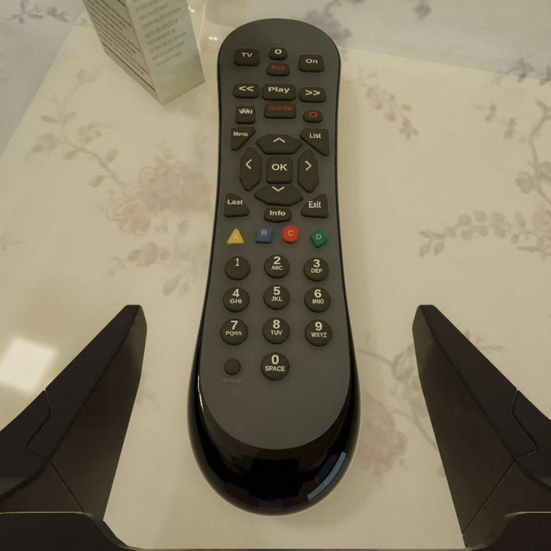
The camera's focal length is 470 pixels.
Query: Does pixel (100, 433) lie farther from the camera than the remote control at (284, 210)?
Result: no
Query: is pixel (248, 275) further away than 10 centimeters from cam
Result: yes
